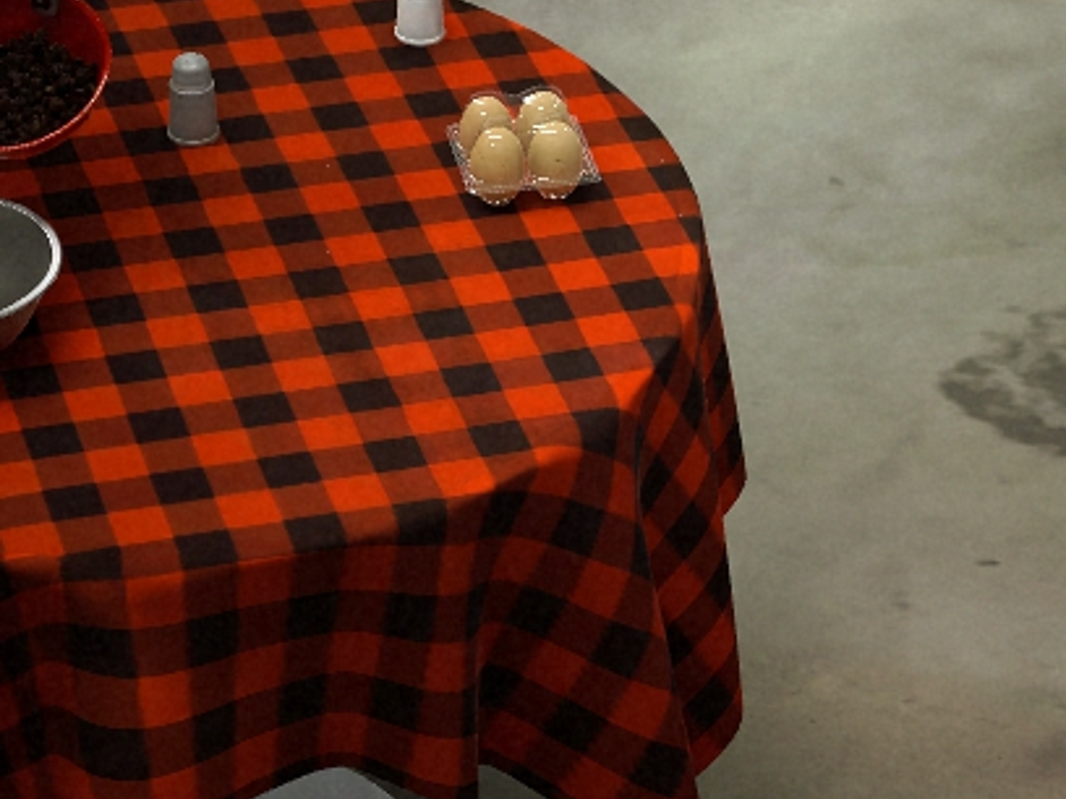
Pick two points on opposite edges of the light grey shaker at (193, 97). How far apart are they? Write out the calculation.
Real size ≈ 7.9 cm
Endpoints: (193, 52), (193, 146)
Size in the image = 146 − 52 = 94 px
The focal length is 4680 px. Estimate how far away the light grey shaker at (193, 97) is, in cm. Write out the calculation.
Distance = focal length × real size ÷ size in the image = 4680 × 7.9 ÷ 94 = 393.3 cm
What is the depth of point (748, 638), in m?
4.552
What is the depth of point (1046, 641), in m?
4.567
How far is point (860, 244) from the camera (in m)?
5.140
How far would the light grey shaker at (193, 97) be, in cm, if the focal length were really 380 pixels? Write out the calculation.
Distance = focal length × real size ÷ size in the image = 380 × 7.9 ÷ 94 = 31.9 cm
